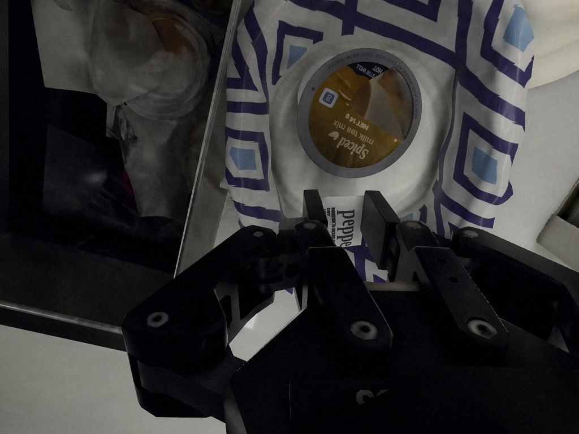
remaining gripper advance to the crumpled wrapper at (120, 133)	0.238 meters.
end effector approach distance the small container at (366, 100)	0.028 meters.
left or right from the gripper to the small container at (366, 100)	Right.
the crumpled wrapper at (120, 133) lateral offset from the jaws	0.198 meters to the left.
